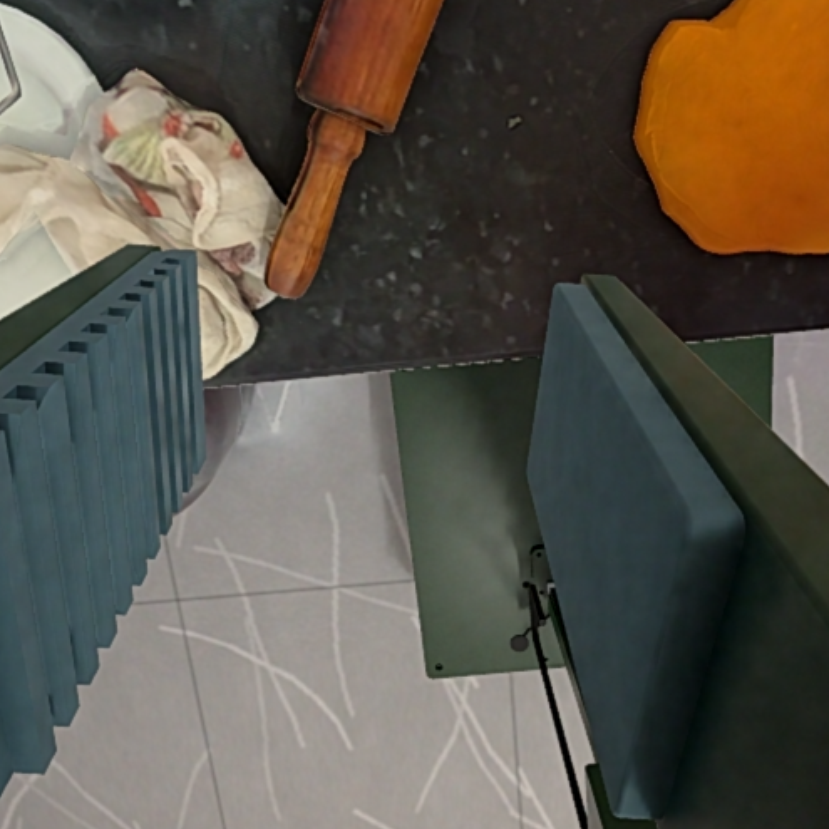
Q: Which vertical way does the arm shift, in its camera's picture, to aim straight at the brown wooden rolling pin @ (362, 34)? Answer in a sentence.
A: Nudge it up.
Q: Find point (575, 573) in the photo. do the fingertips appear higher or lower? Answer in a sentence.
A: The fingertips are higher in the photo.
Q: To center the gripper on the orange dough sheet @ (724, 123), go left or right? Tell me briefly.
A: Looks like right.
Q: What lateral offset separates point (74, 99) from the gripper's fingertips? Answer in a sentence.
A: I'd say 17.2cm left.
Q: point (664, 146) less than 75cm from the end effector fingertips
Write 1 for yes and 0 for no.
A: 1
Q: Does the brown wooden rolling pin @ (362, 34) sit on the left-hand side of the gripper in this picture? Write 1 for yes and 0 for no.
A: 1
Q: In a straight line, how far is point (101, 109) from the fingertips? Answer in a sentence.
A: It measures 37.8cm.
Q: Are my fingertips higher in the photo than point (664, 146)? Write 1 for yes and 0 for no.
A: 0.
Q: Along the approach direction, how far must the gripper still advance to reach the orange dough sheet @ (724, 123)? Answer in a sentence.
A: I'd say 37.1cm.
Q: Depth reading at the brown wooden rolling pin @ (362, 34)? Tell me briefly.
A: Somewhere near 37.1cm.
